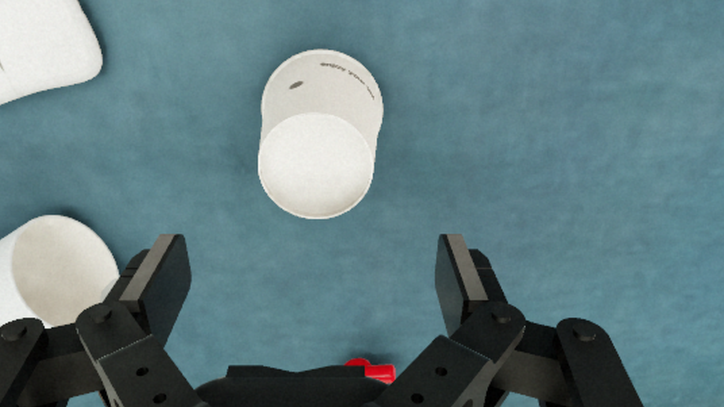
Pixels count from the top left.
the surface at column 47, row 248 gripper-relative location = 19.6 cm to the left / 9.4 cm down / 14.5 cm forward
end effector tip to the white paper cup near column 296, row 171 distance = 6.8 cm
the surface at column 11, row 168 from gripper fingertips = 25.7 cm
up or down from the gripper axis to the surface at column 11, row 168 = down
